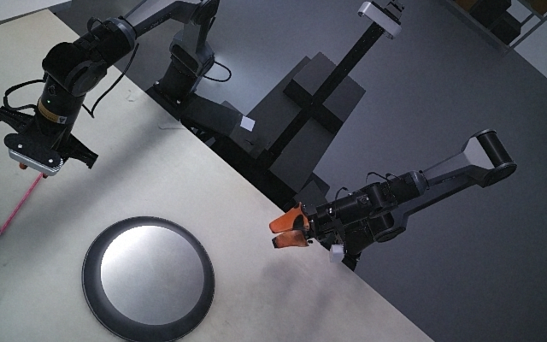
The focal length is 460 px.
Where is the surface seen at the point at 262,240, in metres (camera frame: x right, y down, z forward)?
(-0.025, 0.163, 1.071)

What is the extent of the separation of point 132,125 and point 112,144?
79 mm

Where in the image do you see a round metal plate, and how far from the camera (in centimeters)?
[131, 270], 85.8 centimeters

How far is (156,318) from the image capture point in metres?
0.833

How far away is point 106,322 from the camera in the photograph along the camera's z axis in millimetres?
797

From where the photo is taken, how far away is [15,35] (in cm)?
104.8

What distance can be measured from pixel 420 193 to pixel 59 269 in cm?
70.6

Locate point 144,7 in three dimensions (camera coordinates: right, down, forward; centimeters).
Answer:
(-20.3, -25.6, 71.5)

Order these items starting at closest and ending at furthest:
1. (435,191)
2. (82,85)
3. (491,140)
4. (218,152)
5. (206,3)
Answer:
(82,85)
(206,3)
(491,140)
(435,191)
(218,152)

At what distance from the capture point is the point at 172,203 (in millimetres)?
1006

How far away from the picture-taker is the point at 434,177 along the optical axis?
36.55 inches

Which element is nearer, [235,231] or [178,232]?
[178,232]

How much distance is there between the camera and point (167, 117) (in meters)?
1.137

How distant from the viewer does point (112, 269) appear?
2.762 ft

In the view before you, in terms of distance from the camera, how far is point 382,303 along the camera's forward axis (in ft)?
3.760

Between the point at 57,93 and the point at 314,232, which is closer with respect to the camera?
the point at 57,93

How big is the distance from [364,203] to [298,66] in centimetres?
90.5

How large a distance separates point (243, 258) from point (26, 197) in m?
0.450
